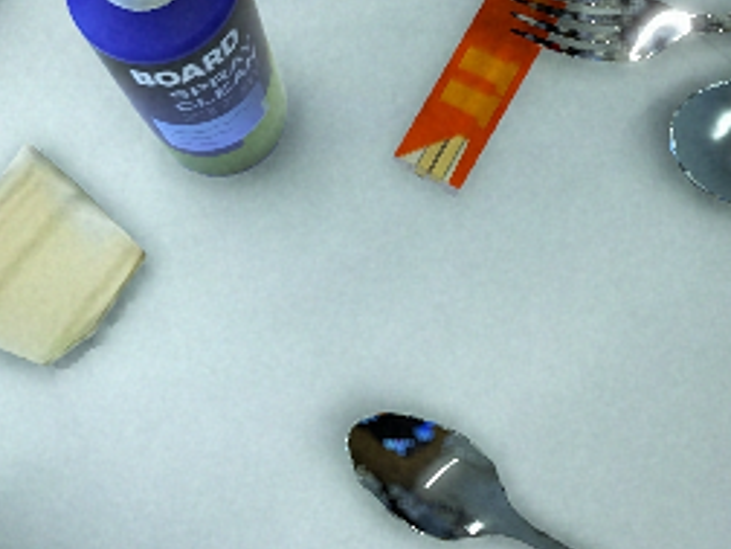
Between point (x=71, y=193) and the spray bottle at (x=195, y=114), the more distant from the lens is point (x=71, y=193).
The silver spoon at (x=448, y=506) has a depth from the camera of 456 mm.
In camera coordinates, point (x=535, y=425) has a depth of 462 mm.
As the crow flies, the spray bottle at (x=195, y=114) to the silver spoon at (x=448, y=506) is 165 mm.
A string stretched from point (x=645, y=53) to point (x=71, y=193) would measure 214 mm.
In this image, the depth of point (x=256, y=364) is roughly 469 mm.
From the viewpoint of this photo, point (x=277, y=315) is 472 mm away.
